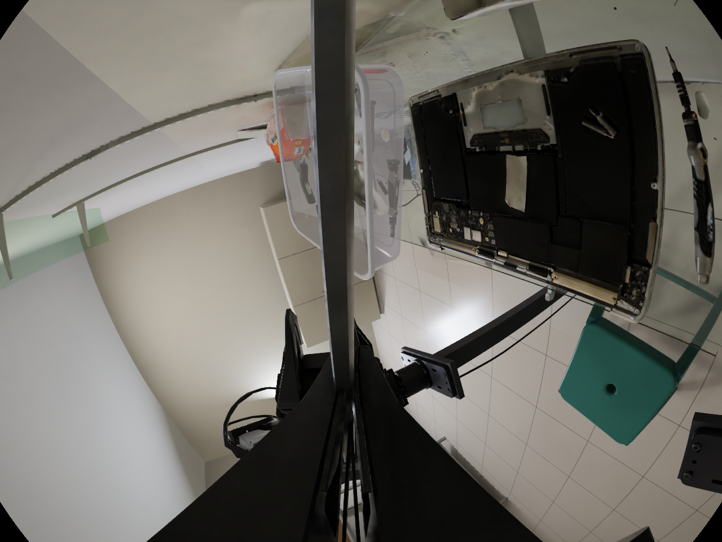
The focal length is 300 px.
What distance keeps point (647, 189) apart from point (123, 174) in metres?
1.284

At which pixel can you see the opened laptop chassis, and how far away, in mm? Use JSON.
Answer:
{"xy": [611, 247], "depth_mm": 171}

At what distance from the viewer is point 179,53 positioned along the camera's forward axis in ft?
0.855

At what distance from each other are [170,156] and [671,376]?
1606 mm

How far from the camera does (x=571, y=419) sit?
115.3 centimetres

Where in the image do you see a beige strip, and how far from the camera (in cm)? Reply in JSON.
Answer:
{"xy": [514, 192], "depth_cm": 25.1}

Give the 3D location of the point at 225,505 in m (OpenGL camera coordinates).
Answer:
(-0.019, -0.032, -0.029)

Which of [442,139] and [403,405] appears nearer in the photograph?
[442,139]

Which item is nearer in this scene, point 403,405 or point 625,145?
point 625,145

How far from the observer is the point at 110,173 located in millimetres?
679

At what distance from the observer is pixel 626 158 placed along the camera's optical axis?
0.138m

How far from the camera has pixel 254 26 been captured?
26.5cm

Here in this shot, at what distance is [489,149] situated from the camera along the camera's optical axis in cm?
26.3

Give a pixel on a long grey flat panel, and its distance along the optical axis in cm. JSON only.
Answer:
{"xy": [340, 75], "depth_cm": 2.8}

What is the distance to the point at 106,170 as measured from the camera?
62.2 centimetres

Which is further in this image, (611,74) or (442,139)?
(442,139)

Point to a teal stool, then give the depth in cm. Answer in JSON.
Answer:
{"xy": [608, 383], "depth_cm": 54.2}

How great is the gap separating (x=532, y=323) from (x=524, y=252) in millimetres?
1307

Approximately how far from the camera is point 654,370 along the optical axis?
40.8 centimetres

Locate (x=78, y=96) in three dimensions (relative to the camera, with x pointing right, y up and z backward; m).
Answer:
(-0.380, 0.234, -0.213)

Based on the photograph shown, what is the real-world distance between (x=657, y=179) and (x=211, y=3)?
0.418 meters
